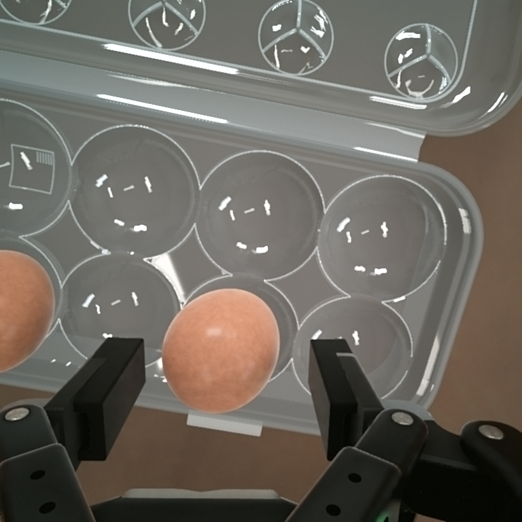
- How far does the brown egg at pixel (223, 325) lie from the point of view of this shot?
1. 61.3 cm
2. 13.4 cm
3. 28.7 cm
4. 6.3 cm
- 2
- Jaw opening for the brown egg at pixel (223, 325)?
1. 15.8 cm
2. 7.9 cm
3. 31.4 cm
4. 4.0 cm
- 4
